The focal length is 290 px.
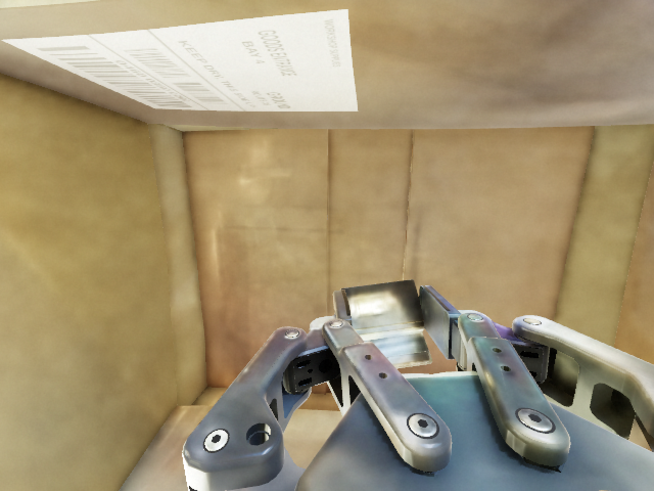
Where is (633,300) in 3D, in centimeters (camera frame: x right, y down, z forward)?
(26.4, 4.7, 26.3)

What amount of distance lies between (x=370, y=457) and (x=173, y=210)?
33.3 cm

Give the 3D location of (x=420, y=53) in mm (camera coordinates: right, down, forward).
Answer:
(41, -85, 130)

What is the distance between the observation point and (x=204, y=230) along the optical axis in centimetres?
36.7

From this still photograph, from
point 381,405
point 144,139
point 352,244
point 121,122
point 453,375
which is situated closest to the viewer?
point 381,405

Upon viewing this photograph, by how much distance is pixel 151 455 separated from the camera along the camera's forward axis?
27.5cm

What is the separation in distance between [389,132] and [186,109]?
21.5cm

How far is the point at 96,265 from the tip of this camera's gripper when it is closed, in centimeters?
21.6

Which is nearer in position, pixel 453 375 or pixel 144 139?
pixel 453 375

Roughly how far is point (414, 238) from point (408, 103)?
19.1cm

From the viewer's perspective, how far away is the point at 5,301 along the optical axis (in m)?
0.163

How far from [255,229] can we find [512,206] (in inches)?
11.88

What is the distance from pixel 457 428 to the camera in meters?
0.072

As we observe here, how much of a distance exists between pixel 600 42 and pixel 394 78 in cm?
8.3

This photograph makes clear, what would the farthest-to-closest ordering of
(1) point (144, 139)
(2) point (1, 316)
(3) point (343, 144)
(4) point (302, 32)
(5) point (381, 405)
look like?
(3) point (343, 144), (1) point (144, 139), (2) point (1, 316), (4) point (302, 32), (5) point (381, 405)

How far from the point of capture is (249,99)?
183mm

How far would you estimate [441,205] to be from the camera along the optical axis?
0.343 meters

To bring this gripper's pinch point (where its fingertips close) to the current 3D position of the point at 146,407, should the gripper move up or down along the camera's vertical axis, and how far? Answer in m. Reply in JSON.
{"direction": "down", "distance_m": 0.126}

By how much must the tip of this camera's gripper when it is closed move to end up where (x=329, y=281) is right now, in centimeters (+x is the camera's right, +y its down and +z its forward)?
(-2.9, 1.4, 20.9)

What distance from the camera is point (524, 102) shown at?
0.618 feet

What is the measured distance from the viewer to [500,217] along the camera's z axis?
0.342m

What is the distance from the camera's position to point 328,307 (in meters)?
0.383

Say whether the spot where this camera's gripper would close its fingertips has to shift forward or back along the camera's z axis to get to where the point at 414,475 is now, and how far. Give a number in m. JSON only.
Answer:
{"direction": "back", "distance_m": 0.106}

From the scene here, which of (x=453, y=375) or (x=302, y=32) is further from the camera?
(x=302, y=32)

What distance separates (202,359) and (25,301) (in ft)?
0.843

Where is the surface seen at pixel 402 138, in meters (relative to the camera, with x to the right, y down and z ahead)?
(0.084, -0.122, 0.334)

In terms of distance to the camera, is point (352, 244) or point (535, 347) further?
point (352, 244)
